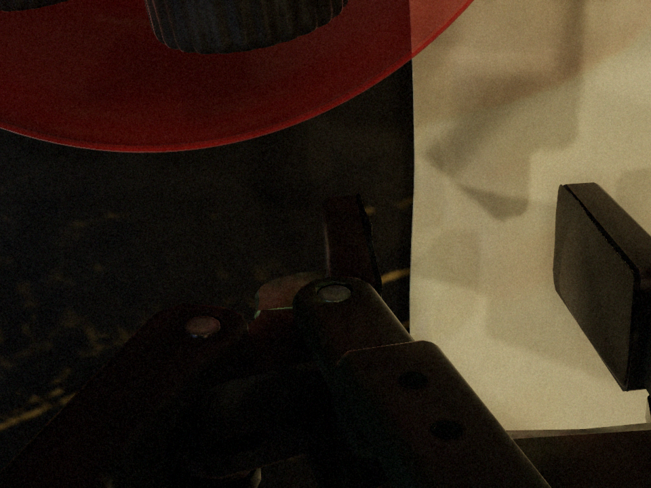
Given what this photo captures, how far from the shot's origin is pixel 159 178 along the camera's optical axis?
0.186 metres

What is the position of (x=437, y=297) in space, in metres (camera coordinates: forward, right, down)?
(0.194, 0.024, 0.012)

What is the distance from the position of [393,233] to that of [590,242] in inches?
2.02

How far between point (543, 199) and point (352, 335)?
0.090 m

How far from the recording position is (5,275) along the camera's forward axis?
19.3 centimetres

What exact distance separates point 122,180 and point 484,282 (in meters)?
0.080

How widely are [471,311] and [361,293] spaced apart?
0.263ft

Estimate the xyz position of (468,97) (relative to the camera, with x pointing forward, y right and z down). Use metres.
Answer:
(0.178, 0.028, -0.029)

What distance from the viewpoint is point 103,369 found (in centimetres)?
10.8

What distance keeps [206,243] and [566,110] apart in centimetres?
7.9

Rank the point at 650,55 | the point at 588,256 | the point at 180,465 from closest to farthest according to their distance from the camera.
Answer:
1. the point at 180,465
2. the point at 588,256
3. the point at 650,55

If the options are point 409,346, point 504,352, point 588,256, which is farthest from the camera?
point 504,352

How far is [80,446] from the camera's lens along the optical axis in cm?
9.4

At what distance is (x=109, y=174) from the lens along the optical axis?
0.185m

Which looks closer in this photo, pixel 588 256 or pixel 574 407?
pixel 588 256

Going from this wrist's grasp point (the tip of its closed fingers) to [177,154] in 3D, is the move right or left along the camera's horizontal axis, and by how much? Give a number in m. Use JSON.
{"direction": "left", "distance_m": 0.055}

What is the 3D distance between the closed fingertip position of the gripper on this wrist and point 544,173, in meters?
0.028

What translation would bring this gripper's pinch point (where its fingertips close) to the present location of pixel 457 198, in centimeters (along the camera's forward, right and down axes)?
(1.5, 0.2, -0.8)

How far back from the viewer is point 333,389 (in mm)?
105

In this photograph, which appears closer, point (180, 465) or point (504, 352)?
point (180, 465)

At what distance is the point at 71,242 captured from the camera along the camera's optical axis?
0.191 m

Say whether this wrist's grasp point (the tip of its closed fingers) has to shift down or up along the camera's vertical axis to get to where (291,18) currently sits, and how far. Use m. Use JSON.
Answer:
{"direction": "up", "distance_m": 0.027}

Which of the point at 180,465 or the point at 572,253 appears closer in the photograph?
the point at 180,465

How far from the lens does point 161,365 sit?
109 mm

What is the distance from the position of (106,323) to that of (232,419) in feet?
0.299

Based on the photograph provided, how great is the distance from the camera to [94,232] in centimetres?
19.0

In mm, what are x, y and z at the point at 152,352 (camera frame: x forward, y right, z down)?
(111, -22, 14)
